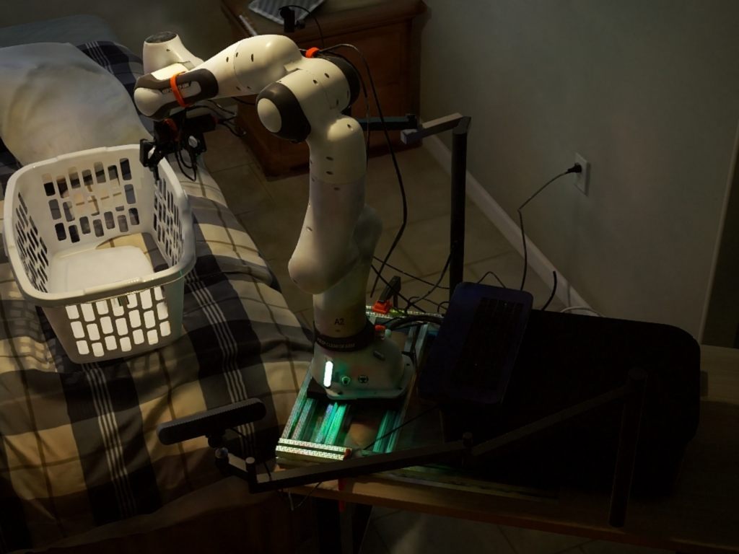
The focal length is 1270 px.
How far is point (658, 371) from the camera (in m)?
2.558
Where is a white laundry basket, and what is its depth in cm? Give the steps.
Pixel: (94, 327)
Opposite edges: (12, 271), (195, 235)
Span in the image = sqrt((195 - 12)**2 + (271 - 235)**2) = 187 px
Actual span ~ 41.4 cm
Distance = focal length * actual span / span in the image = 1270 * 41.4 / 187 = 281.2 cm
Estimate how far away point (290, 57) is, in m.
2.423
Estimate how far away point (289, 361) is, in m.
3.035
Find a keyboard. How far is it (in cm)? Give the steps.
Pixel: (485, 330)
Opposite edges: (437, 333), (515, 358)
Span in the image = sqrt((515 - 437)**2 + (358 - 333)**2) = 82 px
Actual span ~ 17.4 cm
Distance = focal length * actual span / span in the image = 1270 * 17.4 / 82 = 269.5 cm
